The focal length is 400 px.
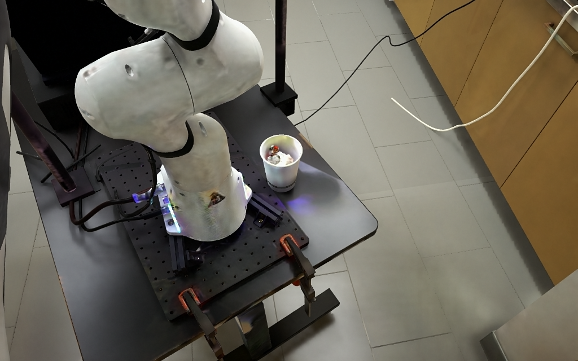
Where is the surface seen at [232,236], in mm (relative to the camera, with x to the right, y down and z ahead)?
(-114, 113, 818)

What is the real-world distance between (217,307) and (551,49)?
132.5cm

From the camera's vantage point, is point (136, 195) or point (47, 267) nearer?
point (136, 195)

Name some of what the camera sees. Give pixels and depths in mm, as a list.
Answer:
- paper cup [282, 179]: 856 mm

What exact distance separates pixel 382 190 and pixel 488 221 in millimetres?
455

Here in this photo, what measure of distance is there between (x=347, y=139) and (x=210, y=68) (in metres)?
1.526

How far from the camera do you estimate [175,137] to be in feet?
1.836

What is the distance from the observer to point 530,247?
1636mm

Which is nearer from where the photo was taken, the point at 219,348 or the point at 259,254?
the point at 219,348

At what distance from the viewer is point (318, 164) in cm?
95.1

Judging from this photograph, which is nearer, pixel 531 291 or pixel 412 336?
pixel 412 336

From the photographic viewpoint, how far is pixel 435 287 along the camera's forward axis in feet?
4.993

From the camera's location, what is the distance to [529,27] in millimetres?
1415

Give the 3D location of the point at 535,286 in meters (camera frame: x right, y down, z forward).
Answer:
(0.936, 0.403, 1.532)

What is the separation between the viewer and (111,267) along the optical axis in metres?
0.789

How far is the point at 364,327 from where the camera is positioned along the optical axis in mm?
1426

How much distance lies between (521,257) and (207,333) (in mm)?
1416

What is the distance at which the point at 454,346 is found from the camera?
1.392m
